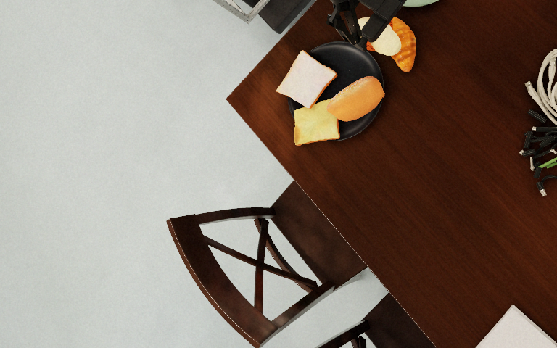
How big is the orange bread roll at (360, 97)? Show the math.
Real span ≈ 13.6 cm
Endpoints: (332, 115), (381, 84)
Span in the image = sqrt((381 - 332)^2 + (115 - 84)^2) = 58 px
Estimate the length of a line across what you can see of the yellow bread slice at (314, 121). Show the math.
Real span ≈ 9.1 cm
Endpoints: (312, 107), (318, 141)
Span in the image = sqrt((318 - 312)^2 + (141 - 107)^2) = 35 px
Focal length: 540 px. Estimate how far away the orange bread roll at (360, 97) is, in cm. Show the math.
Depth = focal length * real span / span in the image = 540 * 13.6 / 58 = 126.6 cm
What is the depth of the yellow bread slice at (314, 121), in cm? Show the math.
Depth = focal length * real span / span in the image = 540 * 9.1 / 35 = 140.4 cm
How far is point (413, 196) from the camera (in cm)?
130.7
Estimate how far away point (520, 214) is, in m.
1.212
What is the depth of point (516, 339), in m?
1.196
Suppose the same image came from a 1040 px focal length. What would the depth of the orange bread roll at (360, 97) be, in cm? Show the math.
Depth = focal length * real span / span in the image = 1040 * 13.6 / 58 = 243.9 cm
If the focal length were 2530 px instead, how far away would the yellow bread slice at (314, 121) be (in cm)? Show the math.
Depth = focal length * real span / span in the image = 2530 * 9.1 / 35 = 657.8 cm
